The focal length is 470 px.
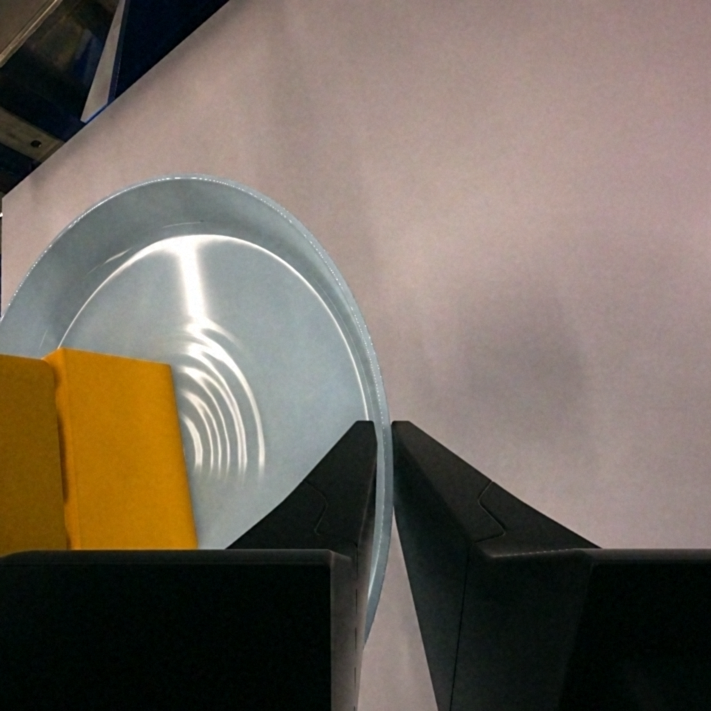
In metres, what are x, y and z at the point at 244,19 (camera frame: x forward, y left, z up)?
(0.331, 0.078, 0.236)

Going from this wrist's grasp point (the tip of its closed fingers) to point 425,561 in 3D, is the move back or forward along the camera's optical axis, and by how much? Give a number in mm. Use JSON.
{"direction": "back", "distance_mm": 33}

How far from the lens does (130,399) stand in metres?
0.143

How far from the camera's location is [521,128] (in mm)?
219

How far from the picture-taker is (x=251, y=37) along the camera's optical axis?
32.4cm

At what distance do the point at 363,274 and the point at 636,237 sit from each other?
4.86 inches

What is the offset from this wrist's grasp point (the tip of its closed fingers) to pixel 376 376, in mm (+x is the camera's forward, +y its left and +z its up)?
(-3, 0, 15)

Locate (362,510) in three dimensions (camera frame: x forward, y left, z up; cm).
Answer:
(6.5, -0.1, -2.1)

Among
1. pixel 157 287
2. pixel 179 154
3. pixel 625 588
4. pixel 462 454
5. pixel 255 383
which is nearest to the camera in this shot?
pixel 625 588

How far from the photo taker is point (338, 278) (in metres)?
0.115

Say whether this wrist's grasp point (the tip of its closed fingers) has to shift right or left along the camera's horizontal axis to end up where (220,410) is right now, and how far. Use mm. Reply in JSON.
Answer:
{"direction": "left", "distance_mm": 48}

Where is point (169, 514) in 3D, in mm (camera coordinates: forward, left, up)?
(141, 56, -47)

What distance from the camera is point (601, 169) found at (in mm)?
199

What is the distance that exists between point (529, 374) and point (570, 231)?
64 mm

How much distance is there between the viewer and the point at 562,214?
0.204 metres

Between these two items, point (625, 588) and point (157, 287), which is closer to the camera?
point (625, 588)

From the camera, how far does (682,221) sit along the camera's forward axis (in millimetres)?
181

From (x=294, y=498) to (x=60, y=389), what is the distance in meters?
0.093

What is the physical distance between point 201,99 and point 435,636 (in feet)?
1.222

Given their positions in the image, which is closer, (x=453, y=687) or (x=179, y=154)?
(x=453, y=687)

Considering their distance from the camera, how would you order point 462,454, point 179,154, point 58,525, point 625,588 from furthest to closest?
point 179,154, point 462,454, point 58,525, point 625,588

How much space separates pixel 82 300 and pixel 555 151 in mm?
212

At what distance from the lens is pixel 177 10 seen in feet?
2.430

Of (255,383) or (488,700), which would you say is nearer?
(488,700)

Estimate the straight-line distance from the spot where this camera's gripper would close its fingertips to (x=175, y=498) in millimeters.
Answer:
74

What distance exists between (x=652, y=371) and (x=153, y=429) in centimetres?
17.9

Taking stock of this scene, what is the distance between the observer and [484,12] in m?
0.239
